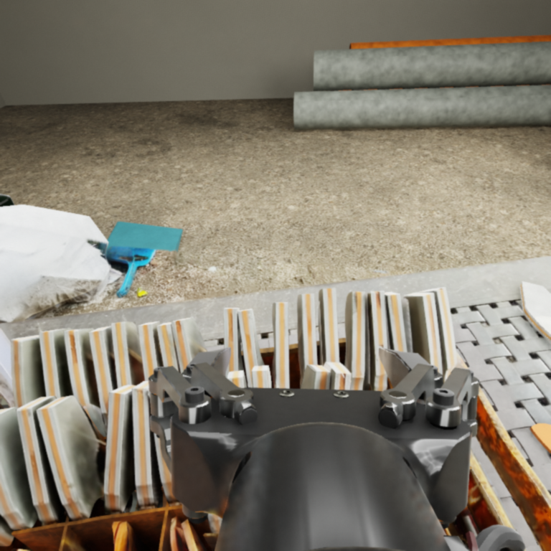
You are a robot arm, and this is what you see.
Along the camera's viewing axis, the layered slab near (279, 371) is 33.9 cm out.
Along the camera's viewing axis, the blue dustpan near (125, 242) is 144.8 cm out.
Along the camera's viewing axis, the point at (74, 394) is 32.5 cm out.
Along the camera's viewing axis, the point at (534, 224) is 144.9 cm out.
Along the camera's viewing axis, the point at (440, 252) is 133.9 cm out.
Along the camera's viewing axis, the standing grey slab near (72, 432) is 28.8 cm out.
